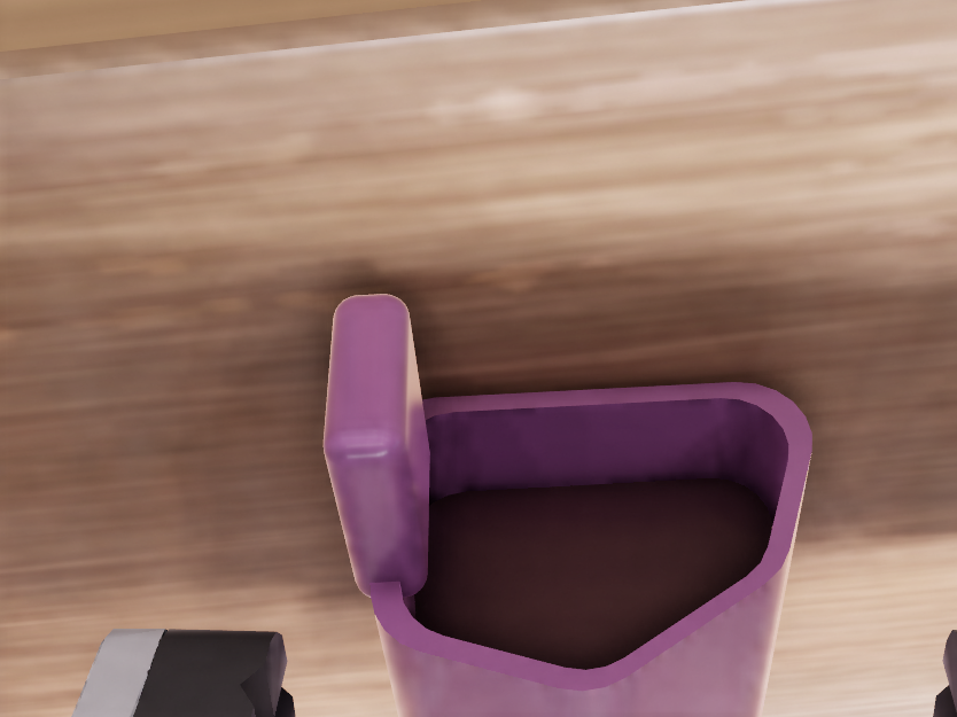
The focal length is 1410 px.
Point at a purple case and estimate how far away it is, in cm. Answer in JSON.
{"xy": [437, 499], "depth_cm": 13.3}
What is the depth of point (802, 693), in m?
0.175
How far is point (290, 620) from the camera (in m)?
0.155
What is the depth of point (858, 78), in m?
0.103
